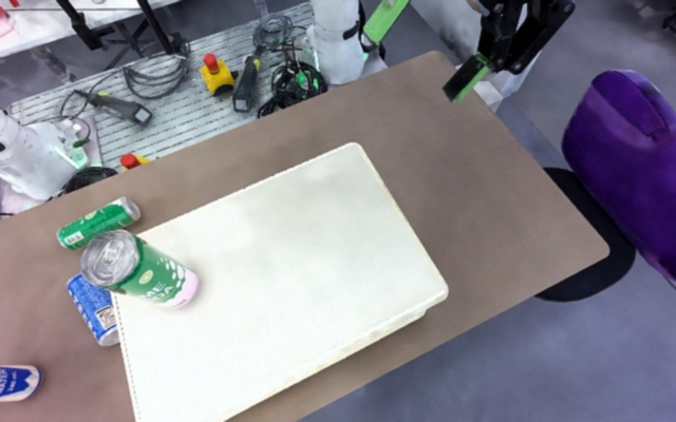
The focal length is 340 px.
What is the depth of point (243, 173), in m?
0.728
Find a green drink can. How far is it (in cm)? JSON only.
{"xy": [78, 229], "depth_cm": 63.4}
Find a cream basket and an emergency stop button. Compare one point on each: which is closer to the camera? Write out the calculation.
Cream basket: at (281, 320), depth ≈ 39.5 cm
Emergency stop button: at (220, 73), depth ≈ 94.4 cm
Depths: 39.5 < 94.4
Closer to the camera: cream basket
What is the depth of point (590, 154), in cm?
103.2
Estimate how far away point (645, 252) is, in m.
1.006
